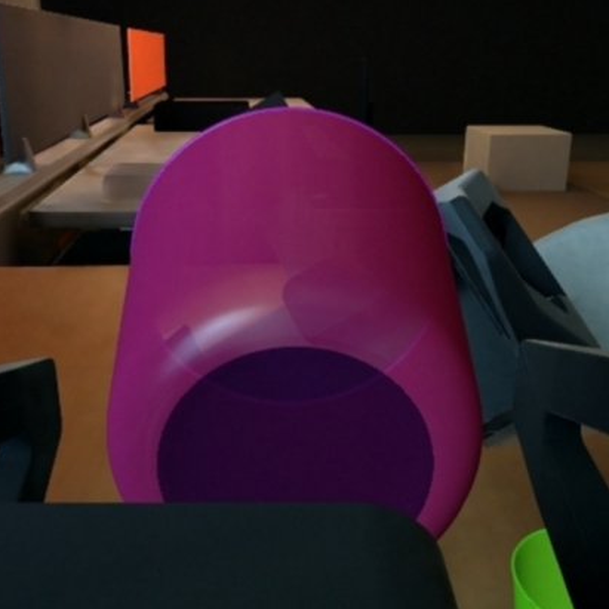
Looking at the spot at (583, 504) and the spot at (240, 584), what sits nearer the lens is the spot at (240, 584).
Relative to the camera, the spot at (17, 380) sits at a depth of one hundred eight millimetres.
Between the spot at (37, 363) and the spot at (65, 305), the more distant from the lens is the spot at (65, 305).
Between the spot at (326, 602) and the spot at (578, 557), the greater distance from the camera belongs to the spot at (578, 557).
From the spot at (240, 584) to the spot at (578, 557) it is seventy-eight millimetres.
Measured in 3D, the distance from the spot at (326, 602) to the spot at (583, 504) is seventy-nine millimetres.
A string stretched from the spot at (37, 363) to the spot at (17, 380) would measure nine millimetres.
